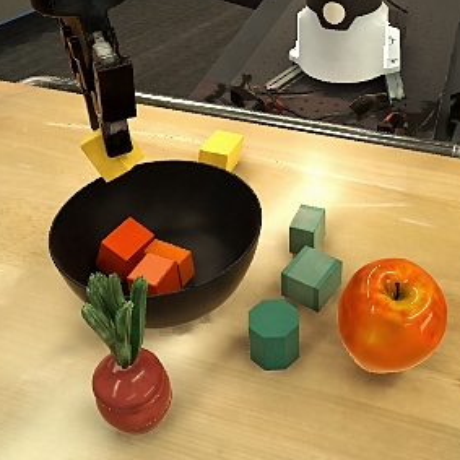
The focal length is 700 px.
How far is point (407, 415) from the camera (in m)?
0.496
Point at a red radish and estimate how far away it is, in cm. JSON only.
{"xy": [129, 376], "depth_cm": 45.9}
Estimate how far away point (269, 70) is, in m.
1.183
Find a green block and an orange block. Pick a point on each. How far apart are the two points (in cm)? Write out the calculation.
Green block: pixel (283, 334), depth ≈ 50.9 cm
Orange block: pixel (153, 247), depth ≈ 59.5 cm
Difference across the image ≈ 12.3 cm
Depth difference = 59.5 − 50.9 = 8.6 cm
Distance = √(difference across the image² + depth difference²) = √(12.3² + 8.6²) = 15.0 cm
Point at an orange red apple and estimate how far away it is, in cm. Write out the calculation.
Position in the image: (403, 316)
Opposite edges: (391, 258), (391, 371)
Size in pixels = 371 − 258 = 113 px
Actual size ≈ 7.7 cm
Depth = focal length × actual size / size in pixels = 700 × 7.7 / 113 = 47.7 cm
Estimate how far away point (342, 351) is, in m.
0.542
